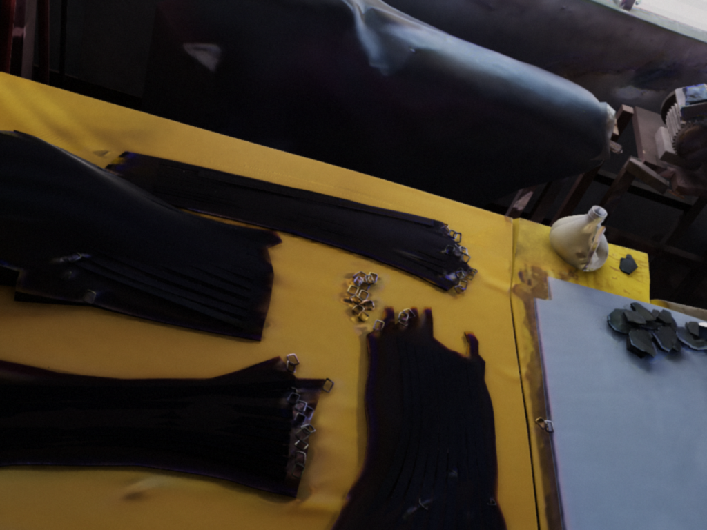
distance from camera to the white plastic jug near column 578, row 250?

234 cm.

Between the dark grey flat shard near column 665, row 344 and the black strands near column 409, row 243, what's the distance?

66 cm.

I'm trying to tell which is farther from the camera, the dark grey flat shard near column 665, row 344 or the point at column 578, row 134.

The point at column 578, row 134.

